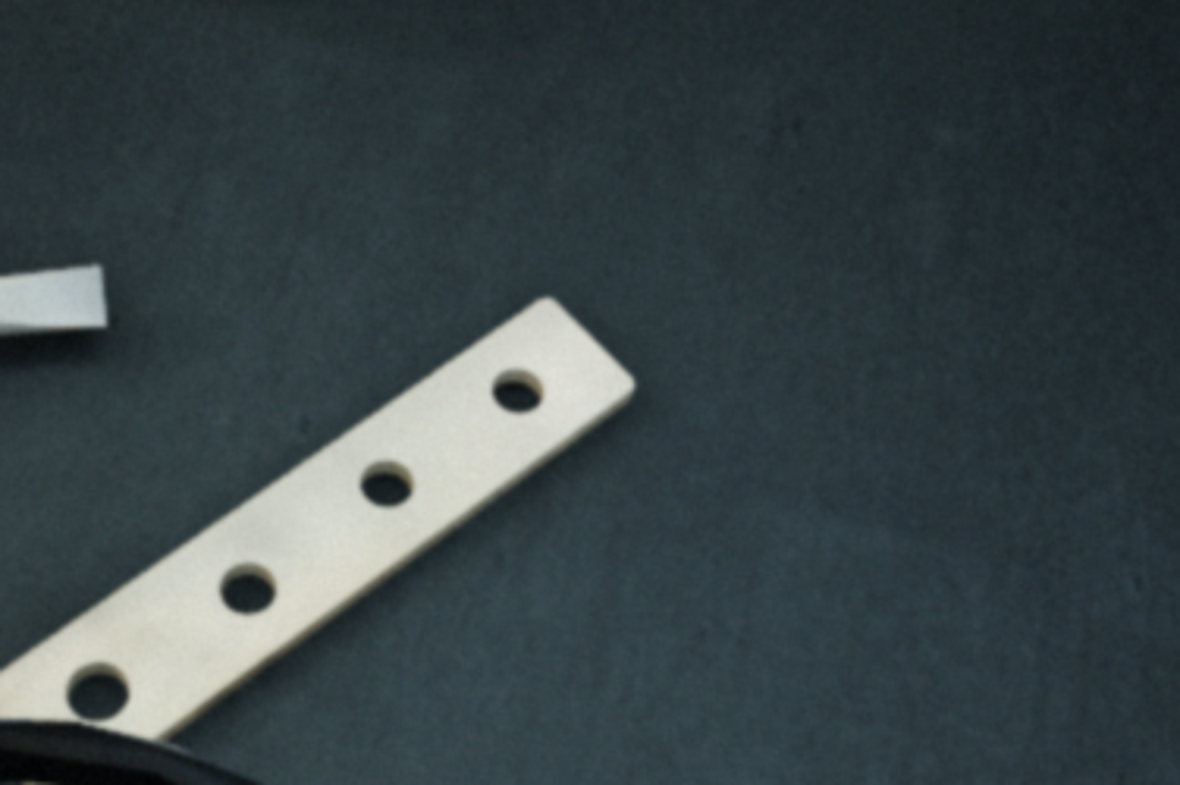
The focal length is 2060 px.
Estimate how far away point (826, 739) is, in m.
0.40
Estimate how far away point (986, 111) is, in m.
0.49
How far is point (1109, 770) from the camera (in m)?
0.40
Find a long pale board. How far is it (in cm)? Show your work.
Position in the image: (353, 547)
Opposite edges: (263, 490), (344, 608)
Apparent span = √((344 - 263)² + (608 - 490)²) = 143 px
Real span ≈ 3.0 cm
Depth = focal length × real span / apparent span = 2060 × 3.0 / 143 = 43.2 cm
